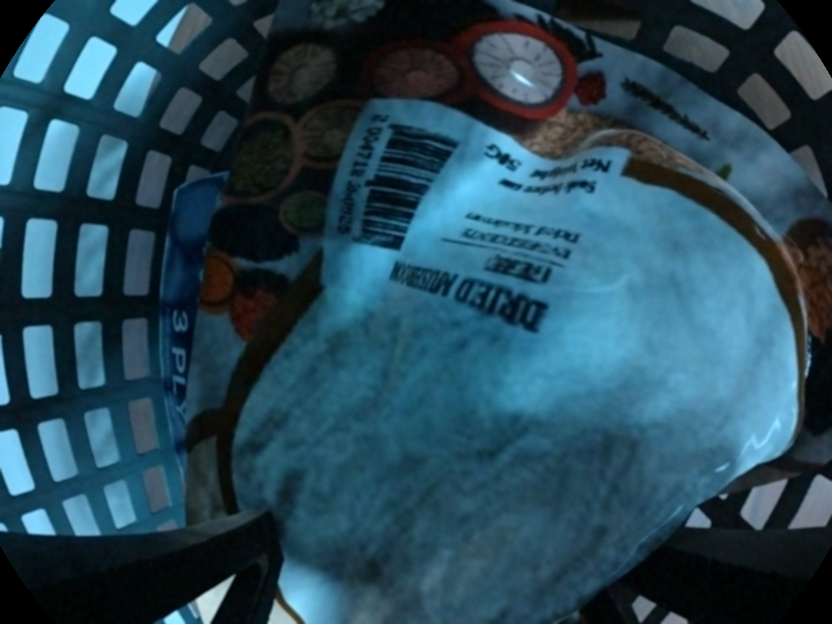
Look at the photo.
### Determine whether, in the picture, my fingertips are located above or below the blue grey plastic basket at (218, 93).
In the picture, the fingertips are below the blue grey plastic basket at (218, 93).

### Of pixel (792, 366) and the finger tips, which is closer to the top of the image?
Pixel (792, 366) is nearer the top of the image than the finger tips.

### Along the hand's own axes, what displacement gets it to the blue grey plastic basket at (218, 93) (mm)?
Go 81 mm left, 143 mm up and 31 mm forward.

